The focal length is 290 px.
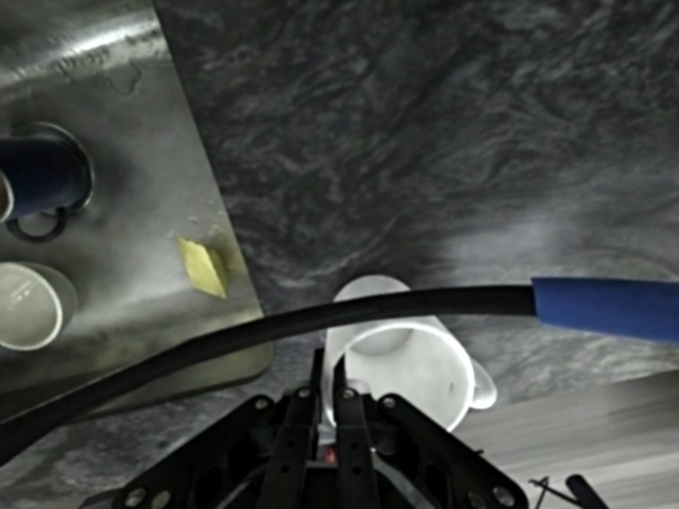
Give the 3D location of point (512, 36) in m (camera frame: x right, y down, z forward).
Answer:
(0.125, -0.157, 0.209)

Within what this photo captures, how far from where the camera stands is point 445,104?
21.9 centimetres

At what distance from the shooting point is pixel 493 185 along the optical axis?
0.234 meters

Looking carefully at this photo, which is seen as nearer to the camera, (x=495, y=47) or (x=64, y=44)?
(x=495, y=47)

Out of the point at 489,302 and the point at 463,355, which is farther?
the point at 463,355

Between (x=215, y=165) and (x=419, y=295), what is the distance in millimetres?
214

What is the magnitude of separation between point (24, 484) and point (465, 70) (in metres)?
0.584

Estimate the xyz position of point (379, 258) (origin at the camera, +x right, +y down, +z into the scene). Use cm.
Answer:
(3.4, 0.3, 24.9)

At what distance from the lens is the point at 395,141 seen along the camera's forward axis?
0.741ft

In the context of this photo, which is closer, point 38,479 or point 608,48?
point 608,48

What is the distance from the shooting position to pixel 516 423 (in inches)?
49.24

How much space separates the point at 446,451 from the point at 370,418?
33 millimetres

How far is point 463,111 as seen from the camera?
0.724ft

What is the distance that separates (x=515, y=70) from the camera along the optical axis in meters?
0.214

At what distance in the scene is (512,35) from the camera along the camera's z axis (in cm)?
20.8

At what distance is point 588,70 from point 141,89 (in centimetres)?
44.6

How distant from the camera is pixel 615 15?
0.673 ft
